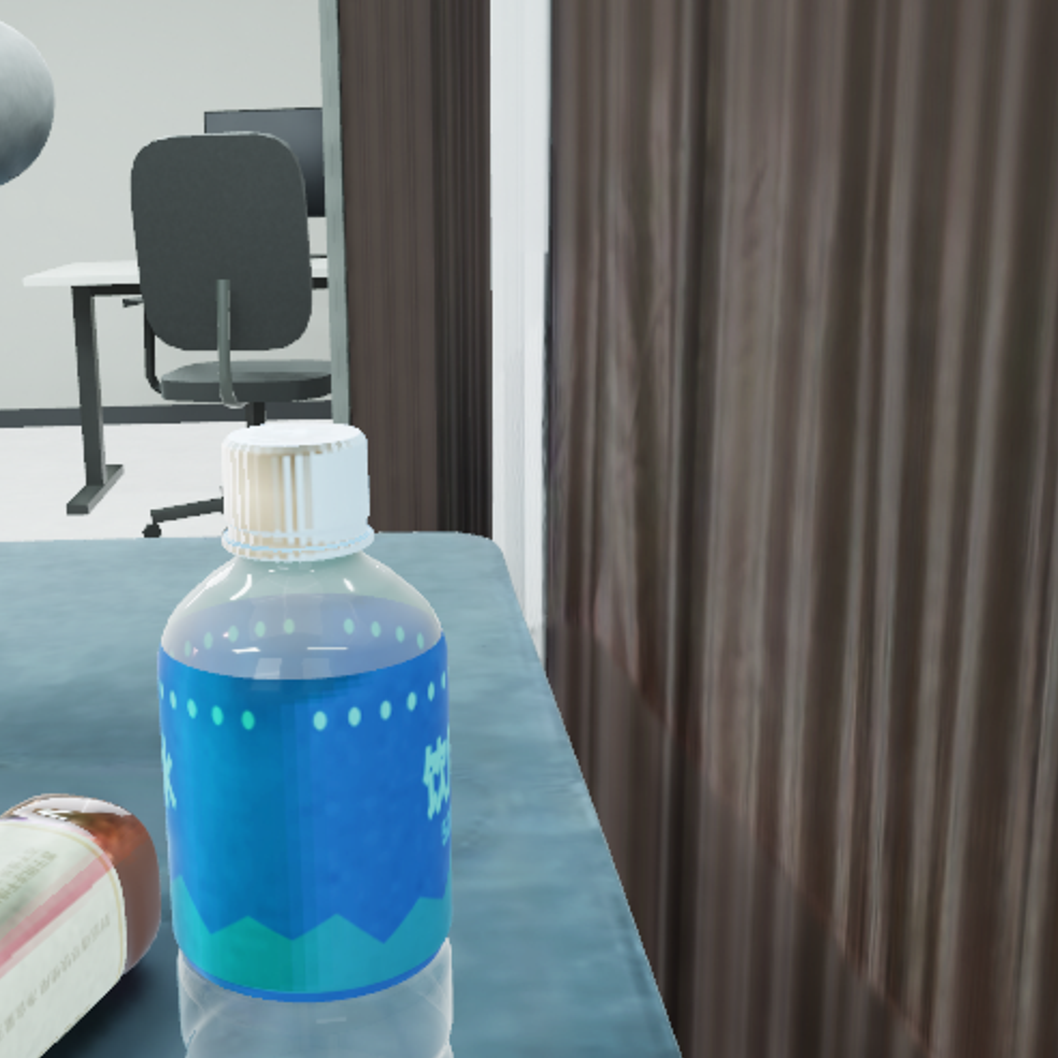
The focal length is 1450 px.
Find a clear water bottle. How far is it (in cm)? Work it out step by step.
Pixel: (334, 1022)
Edge pixels: (167, 850), (451, 845)
Apparent size = √((451 - 167)² + (850 - 845)²) = 284 px
Real size ≈ 6.0 cm
Distance = focal length × real size / apparent size = 1450 × 6.0 / 284 = 30.6 cm
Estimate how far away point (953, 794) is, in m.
0.863
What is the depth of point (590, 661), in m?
1.148
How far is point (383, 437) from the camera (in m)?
1.539
